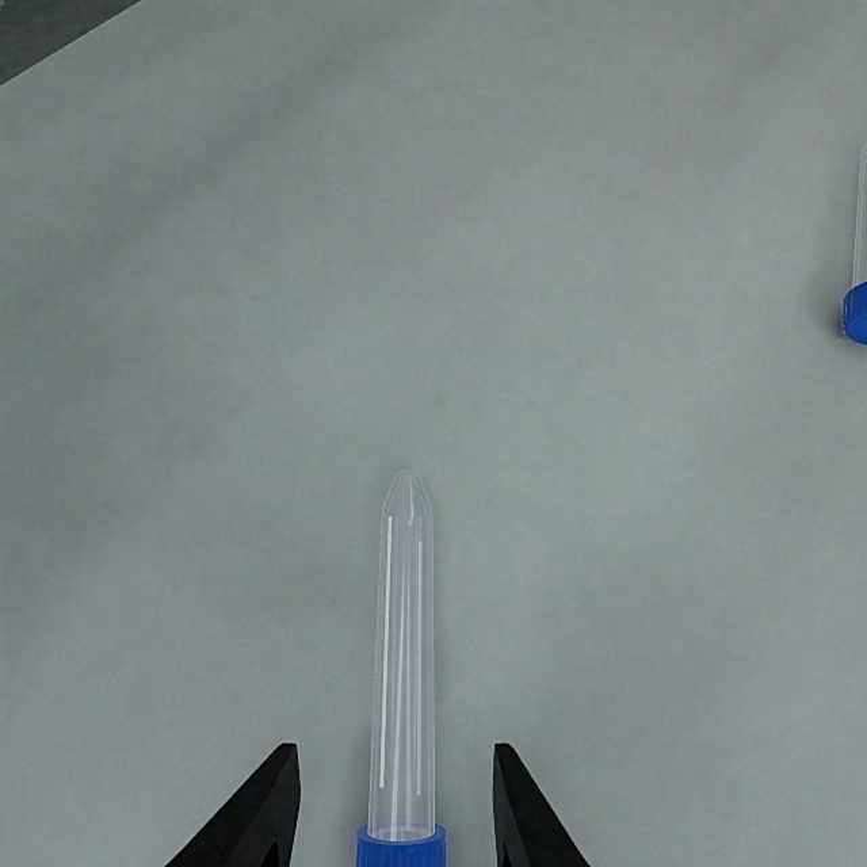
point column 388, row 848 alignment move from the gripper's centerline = 0.00 meters left and 0.03 meters down
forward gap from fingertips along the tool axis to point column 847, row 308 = 0.10 meters
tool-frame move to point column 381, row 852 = 0.00 meters left, 0.03 meters down and 0.01 meters forward
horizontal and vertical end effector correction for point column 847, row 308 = 0.15 meters right and 0.08 meters up
